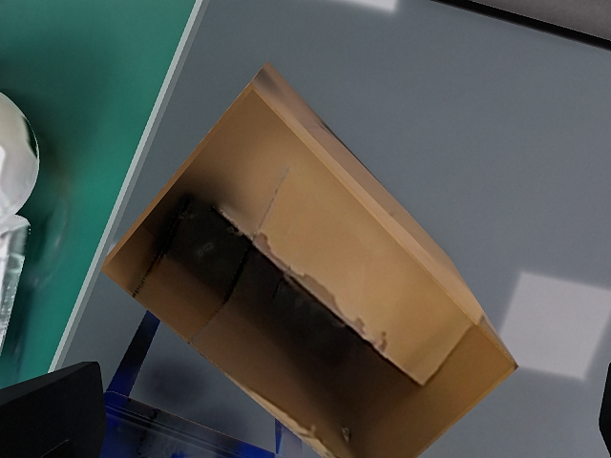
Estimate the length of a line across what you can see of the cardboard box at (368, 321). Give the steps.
Physical size ≈ 50.4 cm
Edges: (182, 164), (471, 408)
Size in pixels = √((471 − 182)² + (408 − 164)²) = 378 px
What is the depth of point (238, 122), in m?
0.816
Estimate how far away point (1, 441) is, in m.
0.074
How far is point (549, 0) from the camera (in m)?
0.779
